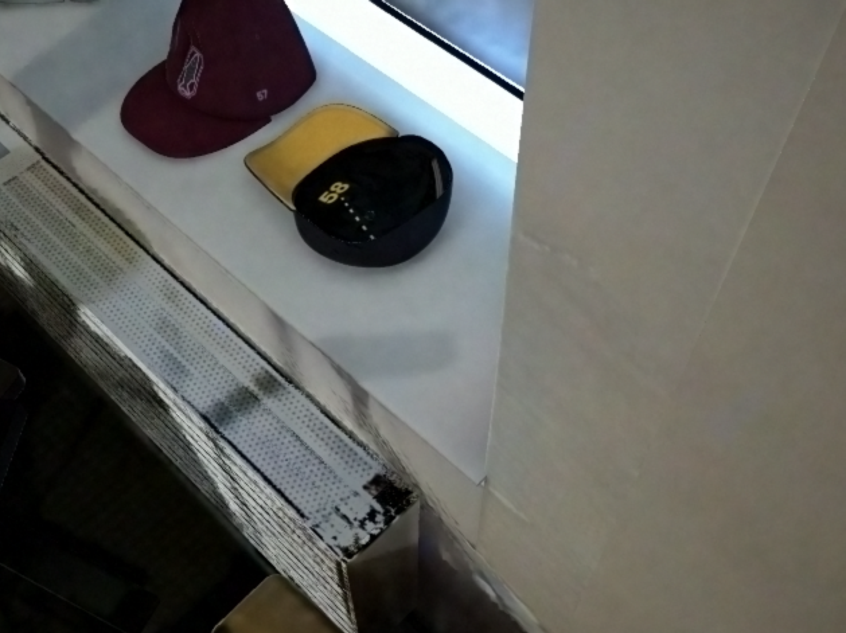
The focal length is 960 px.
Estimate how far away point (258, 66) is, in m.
1.174
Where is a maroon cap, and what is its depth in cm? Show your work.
Location: (246, 69)
Edges: (169, 46), (280, 112)
Apparent size = sqrt((280 - 169)^2 + (112 - 46)^2) = 129 px
True size: about 16.6 cm
Distance from the camera = focal length * true size / apparent size = 960 * 16.6 / 129 = 123.5 cm
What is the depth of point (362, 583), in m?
1.197
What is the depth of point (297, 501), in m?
1.136
